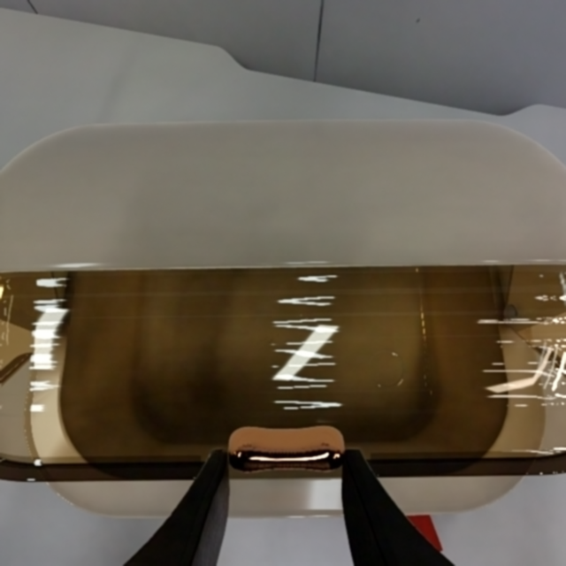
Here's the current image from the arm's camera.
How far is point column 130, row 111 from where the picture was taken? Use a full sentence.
Point column 130, row 111 is at a depth of 45.4 cm.
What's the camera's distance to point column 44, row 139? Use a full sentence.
In camera coordinates, point column 44, row 139 has a depth of 17.0 cm.
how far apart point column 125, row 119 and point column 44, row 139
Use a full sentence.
Point column 125, row 119 and point column 44, row 139 sit about 32.6 cm from each other.
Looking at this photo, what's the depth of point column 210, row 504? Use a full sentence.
The distance from the camera to point column 210, row 504 is 10.5 cm.
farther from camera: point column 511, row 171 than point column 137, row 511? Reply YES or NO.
NO
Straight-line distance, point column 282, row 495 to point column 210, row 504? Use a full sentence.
Between point column 282, row 495 and point column 210, row 504, the distance is 13.5 cm.
